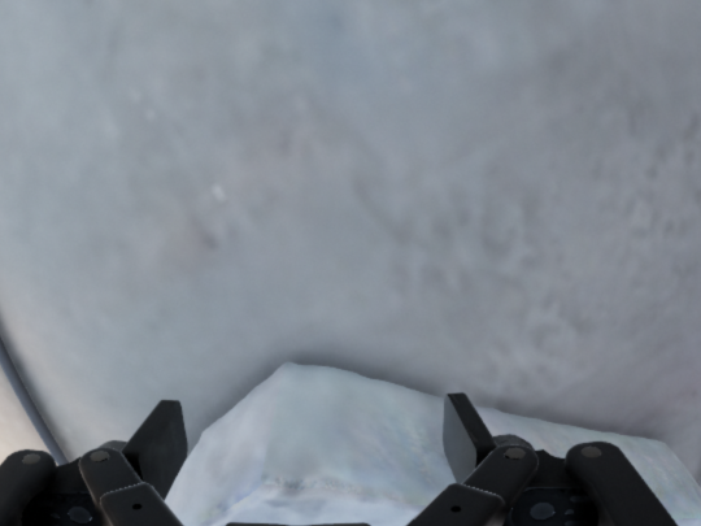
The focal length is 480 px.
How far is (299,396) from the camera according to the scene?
174 mm

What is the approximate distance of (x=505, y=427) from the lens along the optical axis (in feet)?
0.653

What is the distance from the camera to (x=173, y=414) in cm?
13.9

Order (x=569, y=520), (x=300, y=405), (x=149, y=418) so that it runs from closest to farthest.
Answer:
1. (x=569, y=520)
2. (x=149, y=418)
3. (x=300, y=405)

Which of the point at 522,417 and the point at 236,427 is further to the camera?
the point at 522,417

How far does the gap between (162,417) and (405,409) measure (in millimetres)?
97

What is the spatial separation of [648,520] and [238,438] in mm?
141

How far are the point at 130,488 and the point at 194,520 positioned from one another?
0.241ft

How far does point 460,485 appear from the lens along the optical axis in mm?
89

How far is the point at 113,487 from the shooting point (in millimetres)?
90

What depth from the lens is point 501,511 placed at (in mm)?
84

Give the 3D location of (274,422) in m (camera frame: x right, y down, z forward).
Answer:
(-0.026, 0.056, 0.160)

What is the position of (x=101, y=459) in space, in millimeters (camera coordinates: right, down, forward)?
(-61, 49, 100)

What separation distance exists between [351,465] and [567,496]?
0.237ft

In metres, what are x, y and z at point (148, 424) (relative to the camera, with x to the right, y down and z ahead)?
(-0.059, 0.048, 0.126)

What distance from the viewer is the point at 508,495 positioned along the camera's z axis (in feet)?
0.292

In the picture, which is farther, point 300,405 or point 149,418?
point 300,405

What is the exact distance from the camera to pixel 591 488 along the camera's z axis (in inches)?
3.46

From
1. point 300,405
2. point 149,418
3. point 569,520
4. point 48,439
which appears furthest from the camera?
point 48,439

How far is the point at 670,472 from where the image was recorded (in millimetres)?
201

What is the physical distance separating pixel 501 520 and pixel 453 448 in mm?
50

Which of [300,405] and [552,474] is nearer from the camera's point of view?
[552,474]

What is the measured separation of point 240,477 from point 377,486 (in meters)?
0.044
